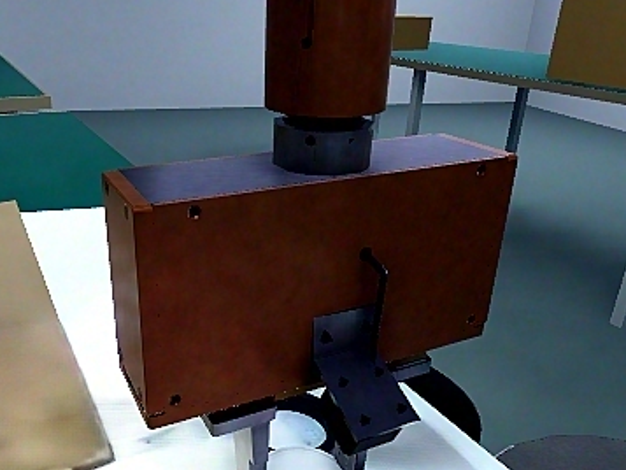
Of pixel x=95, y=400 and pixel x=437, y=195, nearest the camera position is pixel x=437, y=195.
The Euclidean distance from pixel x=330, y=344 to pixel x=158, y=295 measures 7.4 centimetres.
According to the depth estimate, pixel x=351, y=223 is 21.4 centimetres from the camera.
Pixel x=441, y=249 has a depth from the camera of 24.3 centimetres.
